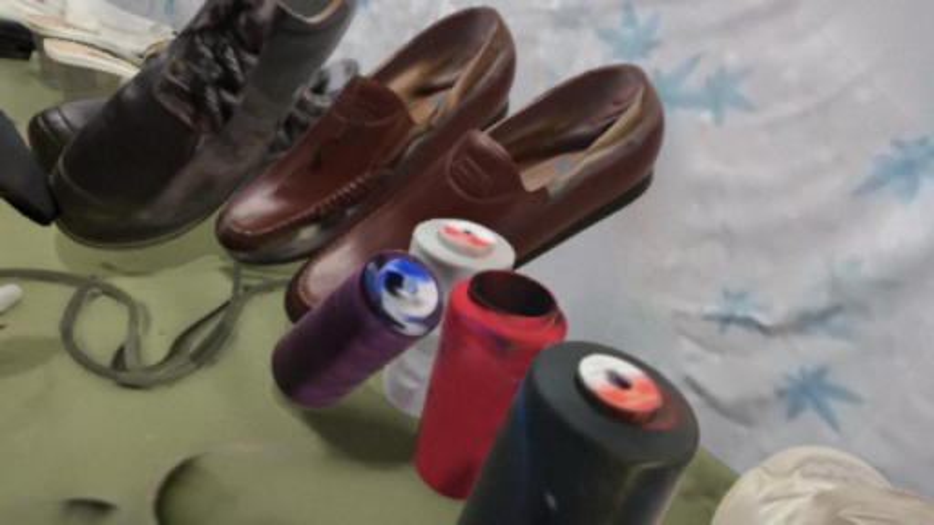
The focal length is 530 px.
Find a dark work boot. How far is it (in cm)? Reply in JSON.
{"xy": [188, 95], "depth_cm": 33.3}
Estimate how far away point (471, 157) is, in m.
0.335
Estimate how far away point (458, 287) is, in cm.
23.1
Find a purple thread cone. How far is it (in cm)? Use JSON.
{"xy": [404, 305], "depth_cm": 21.7}
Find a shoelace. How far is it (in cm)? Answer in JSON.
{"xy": [108, 288], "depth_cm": 31.7}
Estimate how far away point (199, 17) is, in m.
0.335
